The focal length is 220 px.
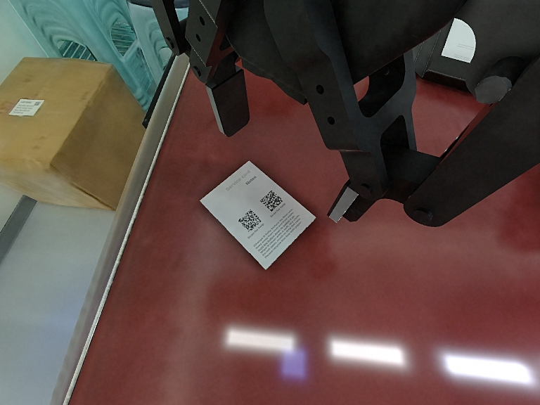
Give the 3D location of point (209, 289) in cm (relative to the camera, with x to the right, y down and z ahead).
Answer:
(-3.9, 5.6, 14.2)

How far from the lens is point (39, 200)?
1035 millimetres

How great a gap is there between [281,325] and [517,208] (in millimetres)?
189

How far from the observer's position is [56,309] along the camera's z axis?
0.873 meters

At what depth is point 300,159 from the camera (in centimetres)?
18.3

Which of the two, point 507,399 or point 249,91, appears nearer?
point 507,399

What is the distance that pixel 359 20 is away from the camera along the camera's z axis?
0.150 feet

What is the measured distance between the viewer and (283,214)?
15.8 centimetres

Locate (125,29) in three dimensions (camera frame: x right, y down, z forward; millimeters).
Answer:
(-791, -945, 1196)

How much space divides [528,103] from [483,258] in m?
0.158

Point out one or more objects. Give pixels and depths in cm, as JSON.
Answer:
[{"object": "small white card", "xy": [244, 211], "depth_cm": 15.9}]

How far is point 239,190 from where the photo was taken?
16.7 centimetres

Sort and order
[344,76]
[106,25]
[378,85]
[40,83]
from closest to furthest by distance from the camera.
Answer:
1. [344,76]
2. [378,85]
3. [40,83]
4. [106,25]

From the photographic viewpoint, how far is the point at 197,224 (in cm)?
16.1

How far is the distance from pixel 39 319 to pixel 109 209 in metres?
0.483

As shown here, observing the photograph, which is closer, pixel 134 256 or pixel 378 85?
pixel 378 85

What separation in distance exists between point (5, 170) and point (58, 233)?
347 mm

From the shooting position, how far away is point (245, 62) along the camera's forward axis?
0.268 feet
